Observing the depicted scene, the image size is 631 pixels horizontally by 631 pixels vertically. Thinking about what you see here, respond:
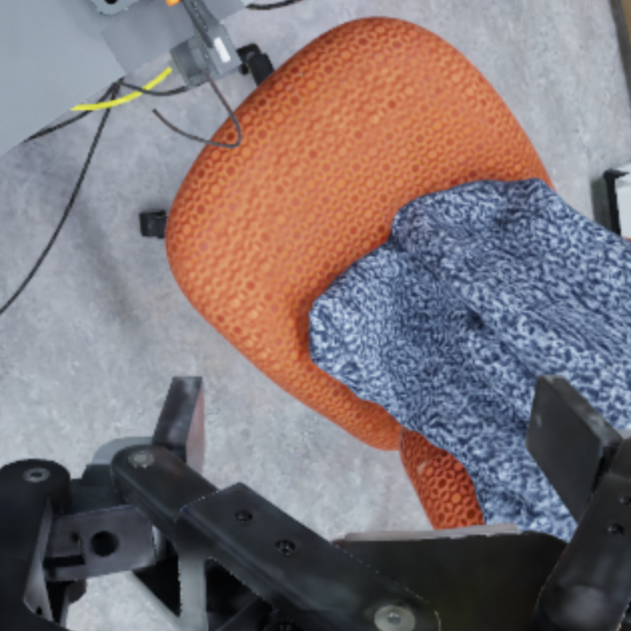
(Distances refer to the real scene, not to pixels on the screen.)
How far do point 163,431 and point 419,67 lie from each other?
2.545ft

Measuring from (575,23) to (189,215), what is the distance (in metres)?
1.177

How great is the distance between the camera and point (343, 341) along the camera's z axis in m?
0.801

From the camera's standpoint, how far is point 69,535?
10.3cm

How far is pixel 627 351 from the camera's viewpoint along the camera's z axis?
0.619 meters

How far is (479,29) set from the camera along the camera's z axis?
4.390 ft

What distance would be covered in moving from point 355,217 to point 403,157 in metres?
0.104

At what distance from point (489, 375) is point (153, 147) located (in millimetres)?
801

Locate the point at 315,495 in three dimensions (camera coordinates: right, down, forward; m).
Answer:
(0.005, 0.449, 1.590)

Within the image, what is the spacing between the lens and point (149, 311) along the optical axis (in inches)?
51.09

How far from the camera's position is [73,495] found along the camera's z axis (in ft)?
0.347

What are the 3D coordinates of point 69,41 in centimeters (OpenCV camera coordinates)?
(-17.7, -20.5, 42.8)

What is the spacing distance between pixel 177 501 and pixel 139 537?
1.7 cm

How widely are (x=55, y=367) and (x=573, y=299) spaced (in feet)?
3.315

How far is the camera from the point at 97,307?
1258 mm

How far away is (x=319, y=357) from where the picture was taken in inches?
32.42

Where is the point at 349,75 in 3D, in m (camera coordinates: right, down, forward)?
(0.048, -0.303, 0.790)

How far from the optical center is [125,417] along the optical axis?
4.442ft
